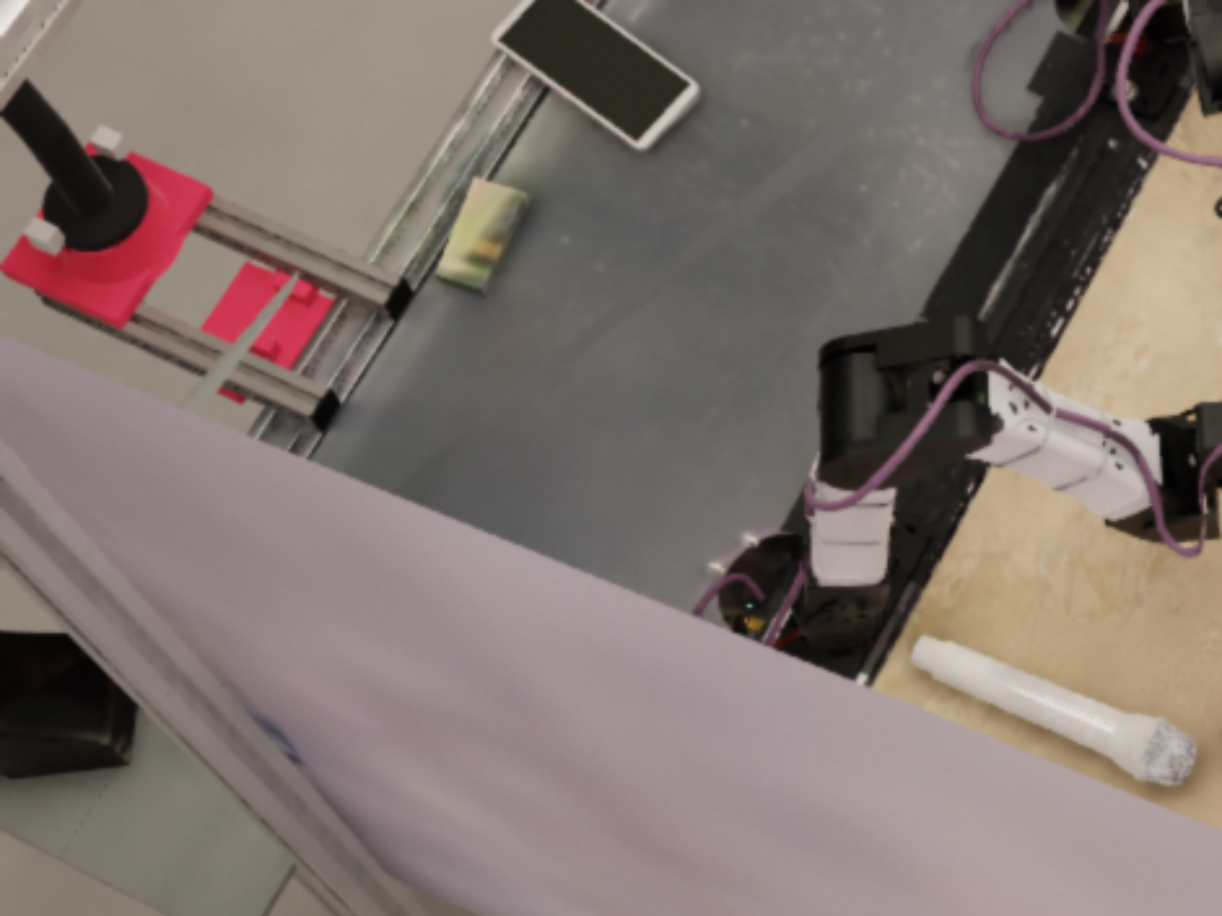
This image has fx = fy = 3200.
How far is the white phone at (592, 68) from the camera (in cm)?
294.8
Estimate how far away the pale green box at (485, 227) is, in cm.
282.5
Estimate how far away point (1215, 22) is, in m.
2.223
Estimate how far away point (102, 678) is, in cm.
250.4
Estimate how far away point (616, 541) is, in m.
2.576
